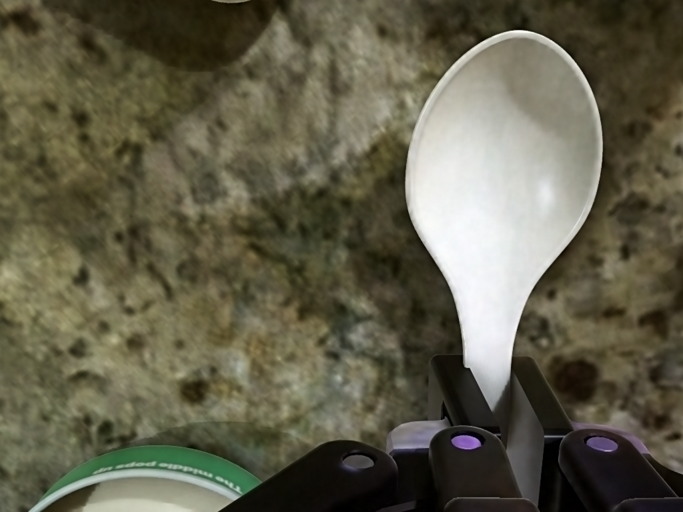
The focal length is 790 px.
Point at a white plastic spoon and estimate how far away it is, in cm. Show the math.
Location: (476, 154)
Edges: (406, 201), (559, 255)
Apparent size = √((559 − 406)² + (255 − 201)²) = 162 px
True size ≈ 3.2 cm
Distance = focal length × true size ÷ apparent size = 790 × 3.2 ÷ 162 = 15.6 cm
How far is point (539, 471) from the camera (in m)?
0.136
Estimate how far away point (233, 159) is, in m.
0.171
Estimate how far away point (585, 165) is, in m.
0.149
